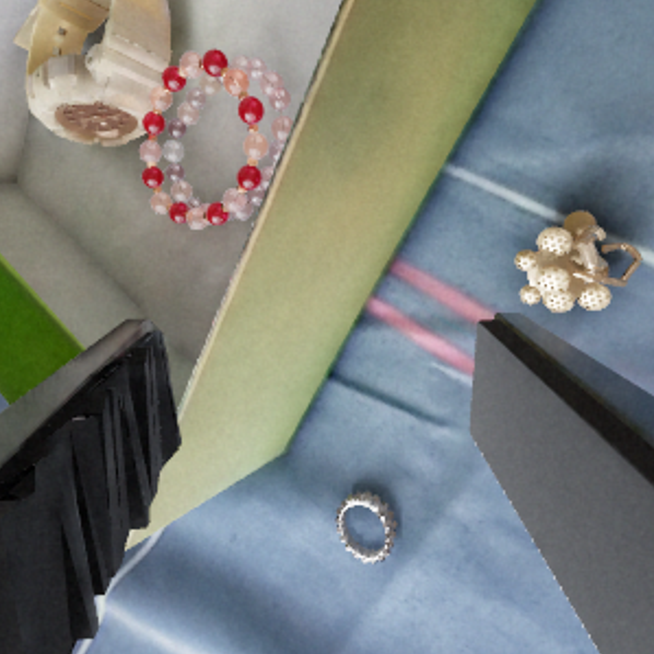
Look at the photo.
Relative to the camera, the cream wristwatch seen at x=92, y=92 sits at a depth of 16.8 centimetres.
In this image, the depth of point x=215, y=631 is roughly 21.9 centimetres.
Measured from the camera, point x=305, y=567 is 20.0 centimetres away.
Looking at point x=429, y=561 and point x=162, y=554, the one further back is point x=162, y=554.
